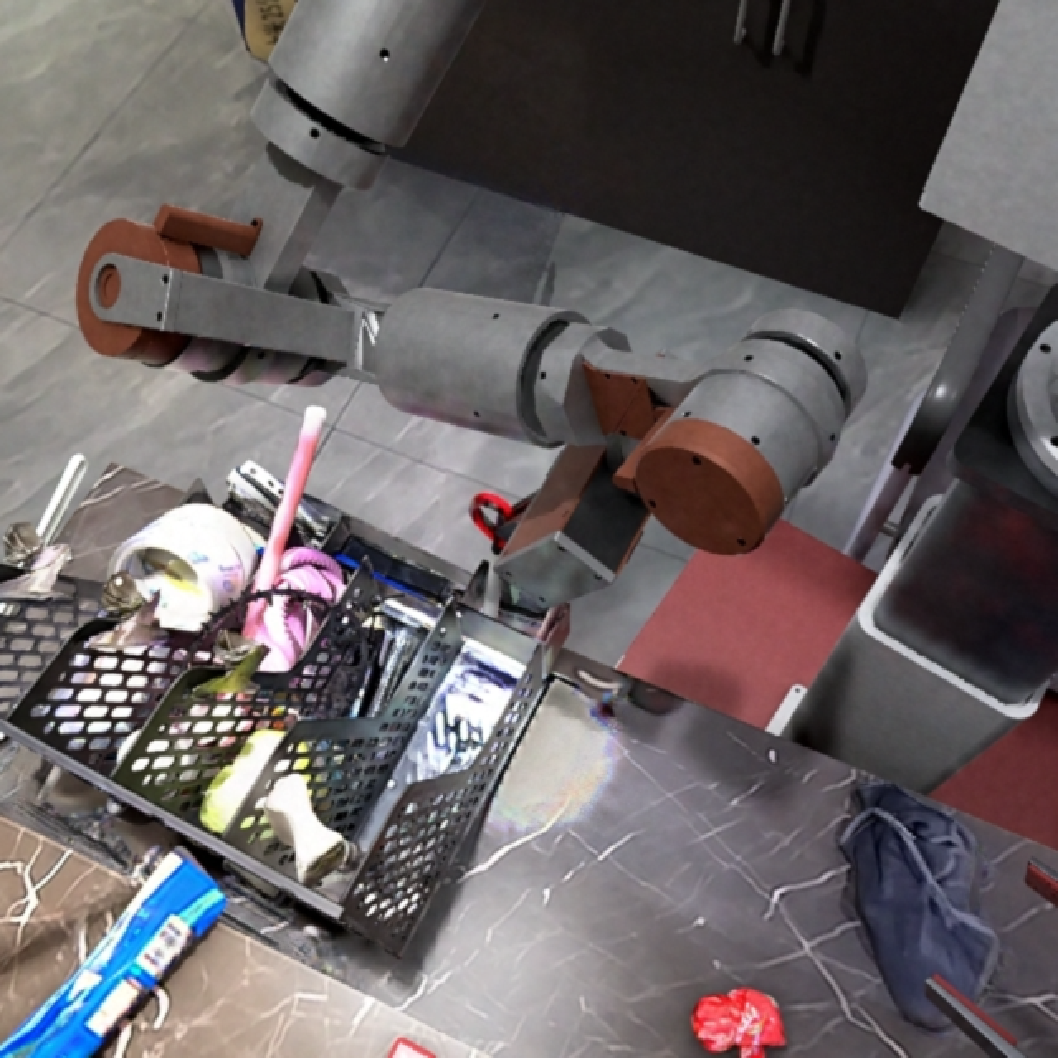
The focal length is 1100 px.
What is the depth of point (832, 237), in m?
1.93
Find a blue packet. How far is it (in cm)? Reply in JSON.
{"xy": [192, 893], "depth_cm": 54.9}
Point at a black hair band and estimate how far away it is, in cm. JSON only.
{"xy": [318, 599], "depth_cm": 86.5}
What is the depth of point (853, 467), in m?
1.90
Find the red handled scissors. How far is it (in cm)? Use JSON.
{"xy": [476, 513], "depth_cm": 79.3}
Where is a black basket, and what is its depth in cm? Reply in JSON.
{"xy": [405, 797], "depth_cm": 65.8}
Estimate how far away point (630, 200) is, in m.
2.06
